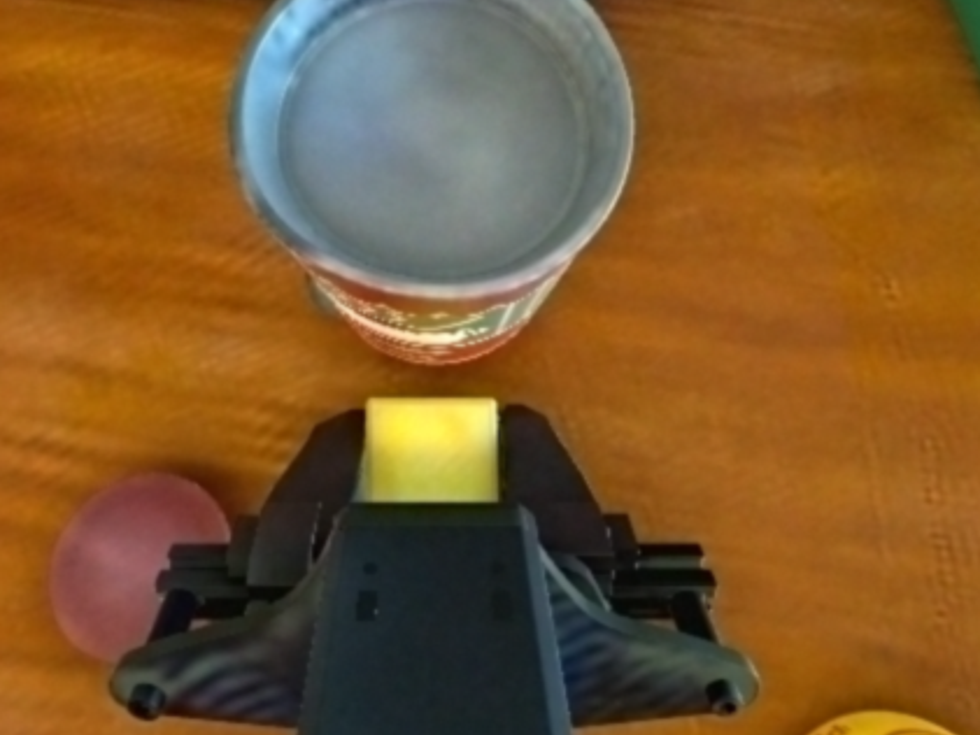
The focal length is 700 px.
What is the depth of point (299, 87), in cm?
13.0
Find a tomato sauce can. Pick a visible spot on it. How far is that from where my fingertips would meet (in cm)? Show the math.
Where the fingertips would meet: at (432, 438), depth ≈ 16.9 cm
Tomato sauce can: at (424, 222), depth ≈ 12.3 cm
Forward = object depth - fingertip depth = 12.3 - 16.9 = -4.6 cm
Right of the fingertips ≈ -0.1 cm
Down from the fingertips ≈ -4.8 cm
Distance = sqrt(forward^2 + right^2 + down^2) = sqrt((-4.6)^2 + (-0.1)^2 + (-4.8)^2) = 6.6 cm
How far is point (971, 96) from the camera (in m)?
0.205
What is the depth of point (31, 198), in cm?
20.0
